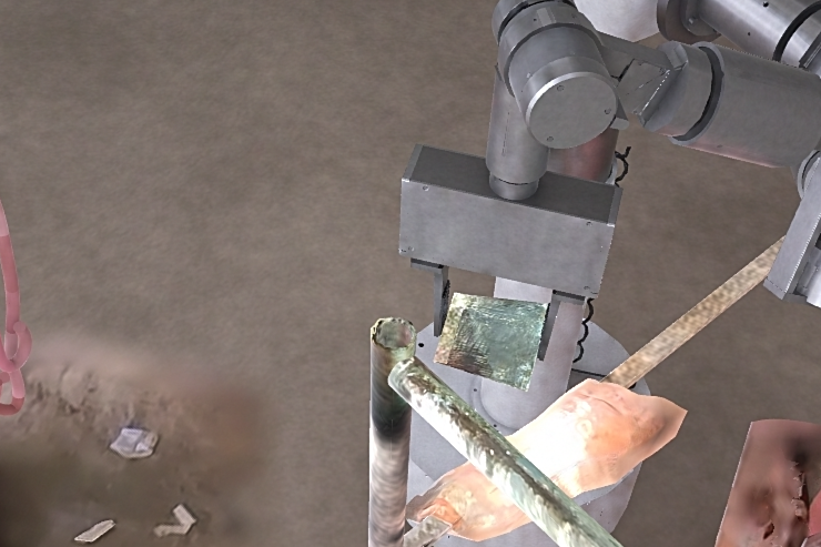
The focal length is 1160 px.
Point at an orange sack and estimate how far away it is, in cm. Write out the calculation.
Pixel: (593, 441)
Edges: (570, 389), (630, 470)
Size in pixels = sqrt((630 - 570)**2 + (470 - 389)**2) = 101 px
True size ~ 14.1 cm
Distance from the camera = focal length * true size / size in pixels = 1160 * 14.1 / 101 = 161.9 cm
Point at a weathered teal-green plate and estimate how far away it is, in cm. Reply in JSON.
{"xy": [493, 327], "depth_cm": 103.7}
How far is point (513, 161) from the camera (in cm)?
83.9
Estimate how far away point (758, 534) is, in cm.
208.1
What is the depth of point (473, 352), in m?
1.018
